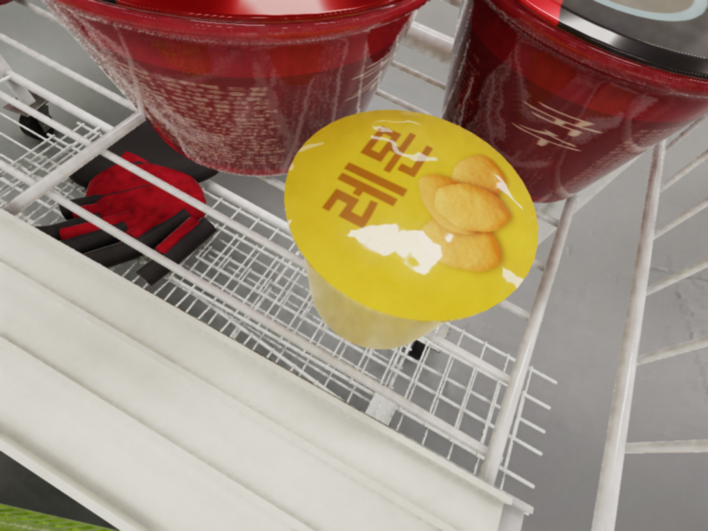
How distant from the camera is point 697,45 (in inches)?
3.05

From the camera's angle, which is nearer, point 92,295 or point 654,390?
point 92,295

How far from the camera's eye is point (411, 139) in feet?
0.259

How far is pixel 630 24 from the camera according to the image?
7.8 centimetres

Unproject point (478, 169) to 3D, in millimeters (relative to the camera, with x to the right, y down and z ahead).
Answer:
(27, -21, 77)

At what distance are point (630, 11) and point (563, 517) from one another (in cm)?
52.8

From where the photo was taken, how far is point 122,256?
0.351 m

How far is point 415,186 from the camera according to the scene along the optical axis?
0.072m

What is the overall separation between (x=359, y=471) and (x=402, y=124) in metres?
0.082

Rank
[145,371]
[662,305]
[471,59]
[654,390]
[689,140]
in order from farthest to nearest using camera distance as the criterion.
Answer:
1. [689,140]
2. [662,305]
3. [654,390]
4. [471,59]
5. [145,371]

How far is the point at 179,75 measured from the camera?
3.15 inches

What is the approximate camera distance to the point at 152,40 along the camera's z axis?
7.2cm

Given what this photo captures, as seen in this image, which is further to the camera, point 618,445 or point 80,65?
point 80,65

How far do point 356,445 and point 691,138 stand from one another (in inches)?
42.94

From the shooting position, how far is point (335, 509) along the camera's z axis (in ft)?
0.260

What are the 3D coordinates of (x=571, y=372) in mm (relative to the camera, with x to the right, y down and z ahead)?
(312, 153, 506)

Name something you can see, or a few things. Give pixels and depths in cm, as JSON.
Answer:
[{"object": "snack rack", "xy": [25, 95], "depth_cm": 52.5}, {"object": "yellow cup", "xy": [384, 238], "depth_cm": 6.6}]

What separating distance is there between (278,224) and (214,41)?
37.3 centimetres
